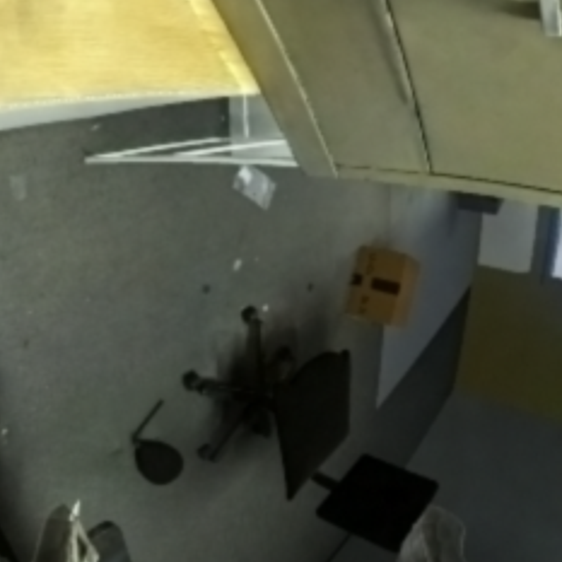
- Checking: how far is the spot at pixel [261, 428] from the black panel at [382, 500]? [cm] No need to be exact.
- 66cm
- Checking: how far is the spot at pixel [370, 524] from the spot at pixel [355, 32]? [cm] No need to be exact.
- 165cm
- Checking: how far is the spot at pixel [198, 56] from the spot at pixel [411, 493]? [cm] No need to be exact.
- 176cm
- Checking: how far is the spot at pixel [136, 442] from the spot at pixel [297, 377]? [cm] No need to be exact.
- 61cm
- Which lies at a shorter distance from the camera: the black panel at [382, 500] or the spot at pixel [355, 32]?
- The spot at pixel [355, 32]
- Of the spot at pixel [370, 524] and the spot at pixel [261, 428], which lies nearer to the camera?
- The spot at pixel [370, 524]
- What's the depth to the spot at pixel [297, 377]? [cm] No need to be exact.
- 143cm
